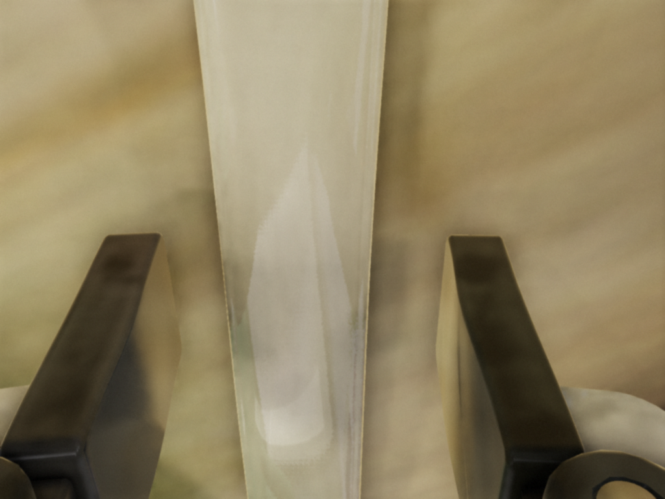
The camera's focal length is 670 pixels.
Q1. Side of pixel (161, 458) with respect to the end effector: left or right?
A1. Left, as far as I can tell.

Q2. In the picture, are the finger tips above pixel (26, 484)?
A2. Yes.

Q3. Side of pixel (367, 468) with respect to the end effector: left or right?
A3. Right, as far as I can tell.

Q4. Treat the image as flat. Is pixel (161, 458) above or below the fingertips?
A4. Pixel (161, 458) appears below the fingertips in the image.

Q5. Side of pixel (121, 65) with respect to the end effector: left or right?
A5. Left, as far as I can tell.

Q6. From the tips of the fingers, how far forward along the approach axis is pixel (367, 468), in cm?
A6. Around 1.4 cm to go.

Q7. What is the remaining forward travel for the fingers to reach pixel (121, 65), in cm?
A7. Around 1.3 cm forward.

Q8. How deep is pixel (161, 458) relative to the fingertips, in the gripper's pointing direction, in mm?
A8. 13 mm more.

